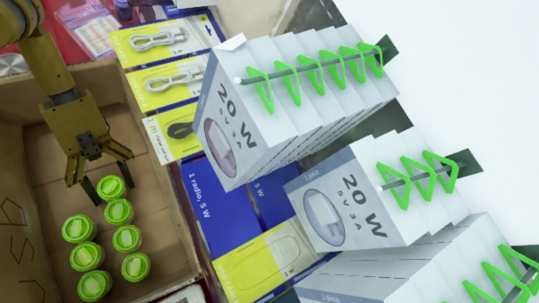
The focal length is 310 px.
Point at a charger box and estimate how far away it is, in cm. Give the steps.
Location: (442, 185)
Endpoints: (415, 125), (461, 219)
Size in pixels = √((461 − 415)² + (219 − 125)²) = 105 px
True size ≈ 9.6 cm
Depth = focal length × true size ÷ size in pixels = 310 × 9.6 ÷ 105 = 28.3 cm
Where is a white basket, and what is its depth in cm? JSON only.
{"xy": [195, 292], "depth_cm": 51.2}
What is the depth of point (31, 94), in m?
0.595
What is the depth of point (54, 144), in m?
0.683
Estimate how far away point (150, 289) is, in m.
0.634
